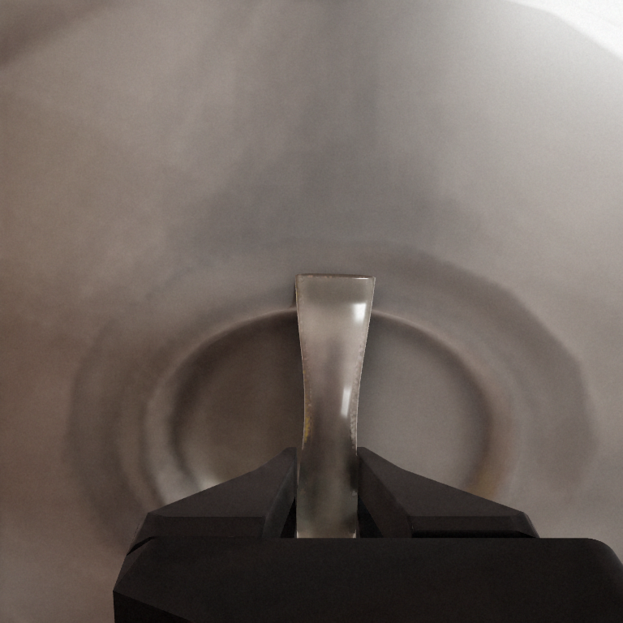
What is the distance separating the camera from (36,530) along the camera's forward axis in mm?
193

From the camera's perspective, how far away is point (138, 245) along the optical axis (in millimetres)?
143

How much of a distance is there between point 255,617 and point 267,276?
7.9cm

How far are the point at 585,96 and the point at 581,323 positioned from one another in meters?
0.051

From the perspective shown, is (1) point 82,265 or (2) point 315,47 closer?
(2) point 315,47

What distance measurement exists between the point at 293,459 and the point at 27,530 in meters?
0.092

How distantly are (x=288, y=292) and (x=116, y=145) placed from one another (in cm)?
4.8

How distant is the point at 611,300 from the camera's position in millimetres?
147

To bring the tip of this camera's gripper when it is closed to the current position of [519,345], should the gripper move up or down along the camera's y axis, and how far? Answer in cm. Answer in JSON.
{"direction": "up", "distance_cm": 3.4}

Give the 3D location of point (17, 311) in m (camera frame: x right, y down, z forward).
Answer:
(-0.067, 0.000, 0.153)

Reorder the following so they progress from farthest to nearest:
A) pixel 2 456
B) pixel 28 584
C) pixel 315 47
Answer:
1. pixel 28 584
2. pixel 2 456
3. pixel 315 47

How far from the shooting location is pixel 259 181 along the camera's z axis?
0.135m

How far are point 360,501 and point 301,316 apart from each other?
0.048 metres

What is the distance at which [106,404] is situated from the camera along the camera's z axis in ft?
0.558

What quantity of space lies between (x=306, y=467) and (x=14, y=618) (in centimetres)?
13.2

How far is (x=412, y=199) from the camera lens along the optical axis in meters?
0.136

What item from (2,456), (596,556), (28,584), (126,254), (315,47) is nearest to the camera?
(596,556)

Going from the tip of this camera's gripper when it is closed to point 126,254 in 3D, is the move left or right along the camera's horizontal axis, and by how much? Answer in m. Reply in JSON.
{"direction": "left", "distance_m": 0.044}

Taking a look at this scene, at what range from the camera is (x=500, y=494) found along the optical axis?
18.6 cm

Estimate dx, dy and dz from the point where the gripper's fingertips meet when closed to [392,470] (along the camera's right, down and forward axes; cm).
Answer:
(1.3, -0.9, -3.8)

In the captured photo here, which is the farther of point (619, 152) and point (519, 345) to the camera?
point (519, 345)

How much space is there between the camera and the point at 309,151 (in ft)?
0.430

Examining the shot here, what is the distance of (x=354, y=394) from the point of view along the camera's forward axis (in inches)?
5.94

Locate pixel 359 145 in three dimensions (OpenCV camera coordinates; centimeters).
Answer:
(0.9, -3.2, 13.0)

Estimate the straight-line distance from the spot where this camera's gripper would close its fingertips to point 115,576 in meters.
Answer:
0.079

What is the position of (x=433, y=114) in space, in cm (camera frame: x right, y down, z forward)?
(2.3, -3.7, 12.7)

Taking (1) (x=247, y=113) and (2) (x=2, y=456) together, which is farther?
(2) (x=2, y=456)
